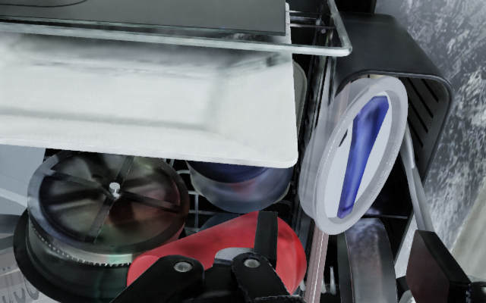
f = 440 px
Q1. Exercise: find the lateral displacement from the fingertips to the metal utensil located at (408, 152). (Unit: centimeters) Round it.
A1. Estimate: 5 centimeters right.

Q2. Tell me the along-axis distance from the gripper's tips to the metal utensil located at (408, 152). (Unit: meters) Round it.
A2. Approx. 0.11 meters.

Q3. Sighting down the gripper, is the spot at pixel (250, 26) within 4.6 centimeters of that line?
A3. Nope.

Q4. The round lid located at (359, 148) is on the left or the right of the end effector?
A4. Right!

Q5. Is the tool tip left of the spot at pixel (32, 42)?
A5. Nope.

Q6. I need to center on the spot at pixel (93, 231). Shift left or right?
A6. left

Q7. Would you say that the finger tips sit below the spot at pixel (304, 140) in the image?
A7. Yep.

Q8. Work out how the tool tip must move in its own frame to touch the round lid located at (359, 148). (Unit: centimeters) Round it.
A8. The gripper should go 2 centimeters right, 2 centimeters up and 7 centimeters forward.

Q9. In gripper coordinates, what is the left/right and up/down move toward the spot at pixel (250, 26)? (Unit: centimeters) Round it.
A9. The sideways and vertical offset from the gripper's axis to the spot at pixel (250, 26) is 4 centimeters left and 8 centimeters up.

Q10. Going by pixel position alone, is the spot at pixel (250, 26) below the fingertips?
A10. Nope.

